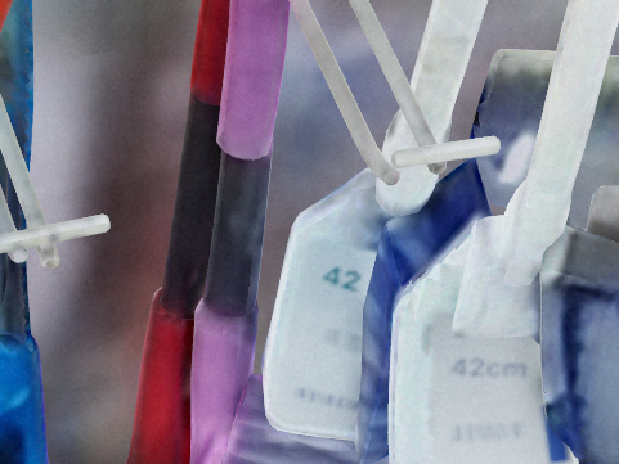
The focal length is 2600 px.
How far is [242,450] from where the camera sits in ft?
3.031

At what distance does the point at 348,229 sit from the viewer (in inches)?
32.72

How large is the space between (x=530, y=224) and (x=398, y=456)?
100mm

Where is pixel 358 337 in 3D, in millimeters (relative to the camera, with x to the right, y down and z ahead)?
(16, 35, 854)

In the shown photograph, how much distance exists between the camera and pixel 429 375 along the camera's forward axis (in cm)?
80.7

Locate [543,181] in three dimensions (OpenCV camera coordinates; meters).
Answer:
(0.067, -0.014, 0.750)

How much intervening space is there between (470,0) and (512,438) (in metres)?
0.152

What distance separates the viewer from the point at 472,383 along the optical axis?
812 mm

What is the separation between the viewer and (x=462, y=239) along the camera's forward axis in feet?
2.630

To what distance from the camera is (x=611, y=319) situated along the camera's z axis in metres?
0.766

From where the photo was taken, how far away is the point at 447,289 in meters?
0.792

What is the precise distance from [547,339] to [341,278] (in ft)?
0.286

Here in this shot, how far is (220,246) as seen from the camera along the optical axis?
866mm

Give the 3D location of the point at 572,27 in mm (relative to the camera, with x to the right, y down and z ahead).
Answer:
(72, -56, 722)

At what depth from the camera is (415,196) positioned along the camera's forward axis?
2.634 feet
